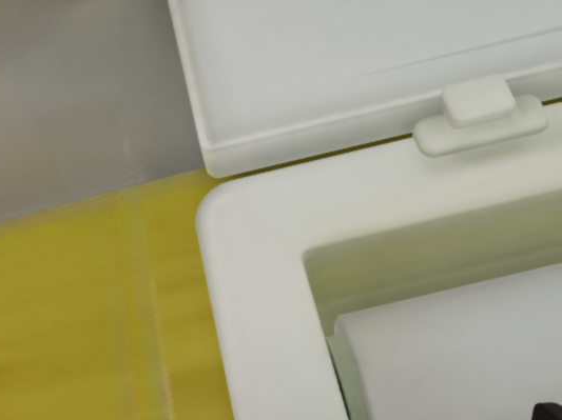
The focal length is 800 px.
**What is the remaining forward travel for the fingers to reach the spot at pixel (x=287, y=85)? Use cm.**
9.0 centimeters

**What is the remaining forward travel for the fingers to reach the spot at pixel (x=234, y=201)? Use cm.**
5.8 centimeters

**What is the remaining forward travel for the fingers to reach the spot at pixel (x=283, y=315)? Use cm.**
3.5 centimeters

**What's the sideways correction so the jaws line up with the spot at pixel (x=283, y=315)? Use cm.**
1.1 centimeters to the right

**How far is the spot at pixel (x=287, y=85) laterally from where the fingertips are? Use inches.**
0.6 inches to the right

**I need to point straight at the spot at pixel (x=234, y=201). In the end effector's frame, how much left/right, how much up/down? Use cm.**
0.3 centimeters to the right, 1.0 centimeters up

